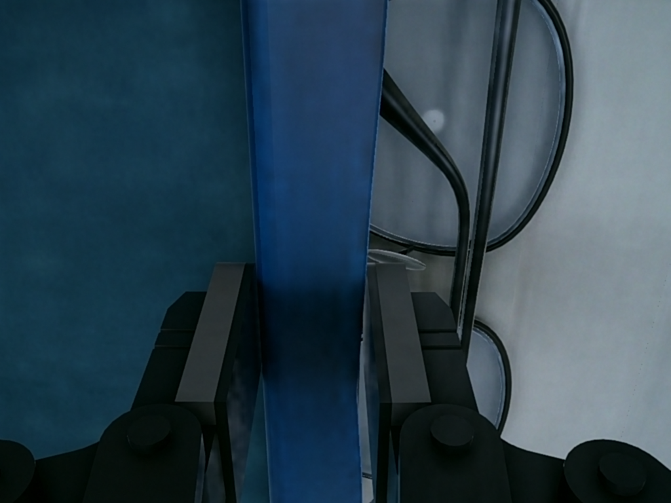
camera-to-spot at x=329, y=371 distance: 124 mm
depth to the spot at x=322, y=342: 121 mm
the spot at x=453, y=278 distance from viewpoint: 127 mm
